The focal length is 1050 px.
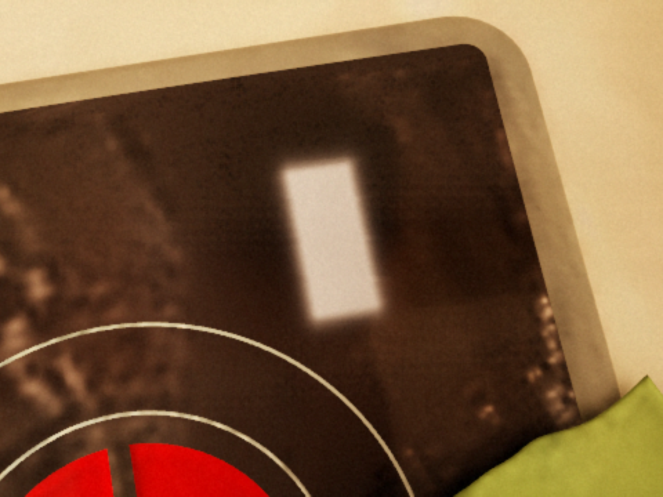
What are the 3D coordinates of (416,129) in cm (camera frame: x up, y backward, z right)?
(2.1, -18.3, 1.5)

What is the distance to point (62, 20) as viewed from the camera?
0.189m

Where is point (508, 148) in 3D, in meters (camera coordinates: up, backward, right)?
(0.018, -0.183, 0.031)

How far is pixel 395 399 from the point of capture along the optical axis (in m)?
0.169

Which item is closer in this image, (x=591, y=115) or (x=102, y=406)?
(x=102, y=406)

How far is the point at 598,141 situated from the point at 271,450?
0.081 m

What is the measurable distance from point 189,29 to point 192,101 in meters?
0.017

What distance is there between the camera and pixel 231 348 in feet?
0.558

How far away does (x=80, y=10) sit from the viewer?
0.190 meters

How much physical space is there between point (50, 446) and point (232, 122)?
6.2 centimetres

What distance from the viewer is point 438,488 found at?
166mm

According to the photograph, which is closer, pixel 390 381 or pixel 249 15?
pixel 390 381

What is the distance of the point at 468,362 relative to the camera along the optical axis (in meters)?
0.172

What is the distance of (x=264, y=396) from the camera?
0.168 meters

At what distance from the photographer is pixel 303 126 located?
182 millimetres

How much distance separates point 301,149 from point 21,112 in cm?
4.9

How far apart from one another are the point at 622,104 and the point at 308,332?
0.072 metres

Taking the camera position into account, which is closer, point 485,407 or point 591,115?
point 485,407

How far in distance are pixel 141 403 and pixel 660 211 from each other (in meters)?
0.096

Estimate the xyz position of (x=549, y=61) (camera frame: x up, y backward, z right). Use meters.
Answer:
(0.034, -0.193, 0.040)

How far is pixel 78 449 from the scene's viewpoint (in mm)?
164
